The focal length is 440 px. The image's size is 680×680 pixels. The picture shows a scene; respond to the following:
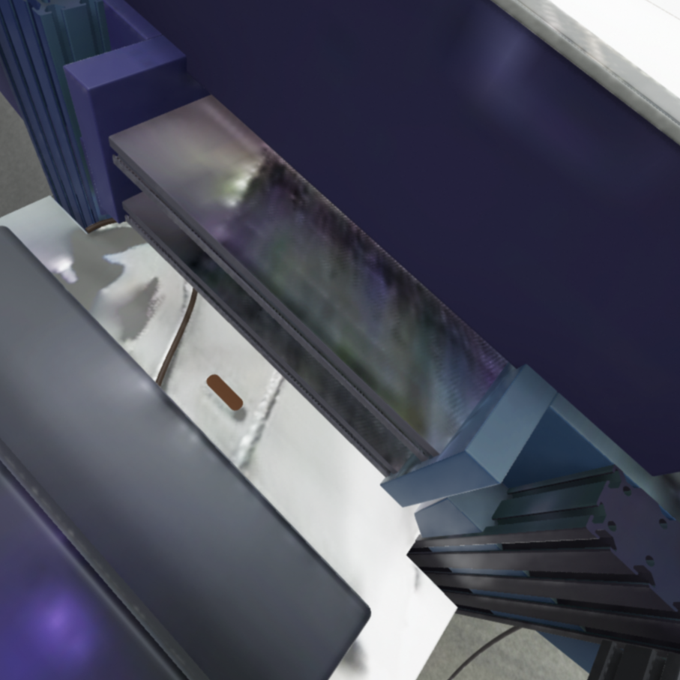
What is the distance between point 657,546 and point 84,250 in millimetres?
416

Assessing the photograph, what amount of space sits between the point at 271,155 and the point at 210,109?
0.049 metres

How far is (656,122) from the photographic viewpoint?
5.07 inches

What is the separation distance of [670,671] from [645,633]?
36 mm

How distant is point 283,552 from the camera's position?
0.232m

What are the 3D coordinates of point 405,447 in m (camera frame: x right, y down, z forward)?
(0.039, 0.065, 0.266)

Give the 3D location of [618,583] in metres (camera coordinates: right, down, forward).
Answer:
(0.123, 0.107, 0.197)

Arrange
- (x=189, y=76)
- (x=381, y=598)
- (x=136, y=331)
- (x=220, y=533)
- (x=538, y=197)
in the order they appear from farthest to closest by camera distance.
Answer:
(x=136, y=331), (x=381, y=598), (x=189, y=76), (x=220, y=533), (x=538, y=197)

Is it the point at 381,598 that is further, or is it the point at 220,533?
the point at 381,598

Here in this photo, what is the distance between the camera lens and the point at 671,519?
20.4 cm

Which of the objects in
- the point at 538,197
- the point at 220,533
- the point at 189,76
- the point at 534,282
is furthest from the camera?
the point at 189,76

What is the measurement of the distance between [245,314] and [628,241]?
199 mm

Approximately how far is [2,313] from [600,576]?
1.119 feet

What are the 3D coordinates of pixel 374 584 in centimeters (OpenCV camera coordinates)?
(2.4, 17.2, 30.8)

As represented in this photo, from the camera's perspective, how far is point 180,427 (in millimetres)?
245

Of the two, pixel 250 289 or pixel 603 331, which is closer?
pixel 603 331

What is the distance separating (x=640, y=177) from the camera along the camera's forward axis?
0.141 meters

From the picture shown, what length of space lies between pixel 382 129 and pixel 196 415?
0.234 m

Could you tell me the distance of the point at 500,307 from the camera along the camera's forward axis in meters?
0.207

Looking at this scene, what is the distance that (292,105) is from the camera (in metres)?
0.214

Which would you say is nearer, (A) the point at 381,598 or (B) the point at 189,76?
(B) the point at 189,76

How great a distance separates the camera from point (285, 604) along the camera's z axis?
22.2cm

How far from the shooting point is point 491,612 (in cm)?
32.5
